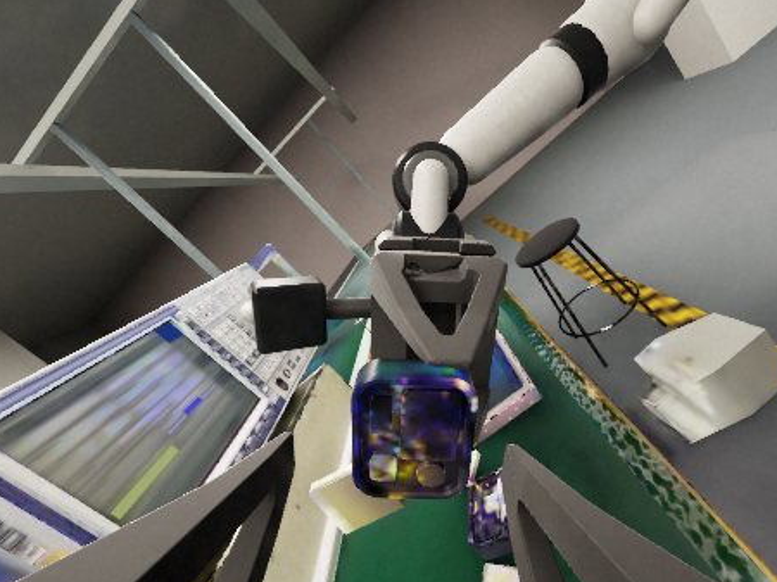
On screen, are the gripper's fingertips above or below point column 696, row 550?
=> above
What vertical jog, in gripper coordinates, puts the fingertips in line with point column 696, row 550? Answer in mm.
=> down by 74 mm
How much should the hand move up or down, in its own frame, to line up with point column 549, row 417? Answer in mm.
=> down by 92 mm
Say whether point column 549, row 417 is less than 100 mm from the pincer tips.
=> no
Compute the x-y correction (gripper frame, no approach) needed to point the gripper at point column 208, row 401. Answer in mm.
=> left by 186 mm / down by 118 mm
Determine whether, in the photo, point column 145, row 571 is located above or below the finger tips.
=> below
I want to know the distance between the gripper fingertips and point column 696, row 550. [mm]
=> 151 mm
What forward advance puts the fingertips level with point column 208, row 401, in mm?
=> 191 mm
